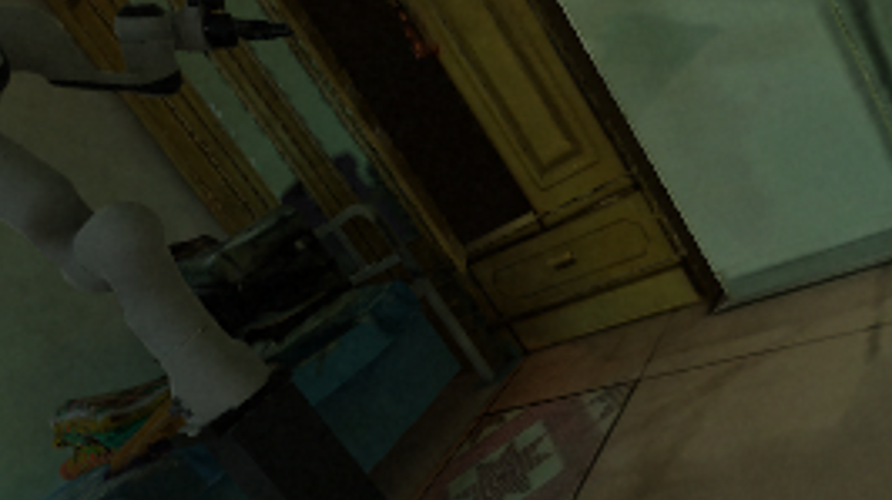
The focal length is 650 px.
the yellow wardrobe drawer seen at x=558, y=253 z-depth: 1.68 metres
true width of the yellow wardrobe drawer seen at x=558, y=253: 0.22 metres
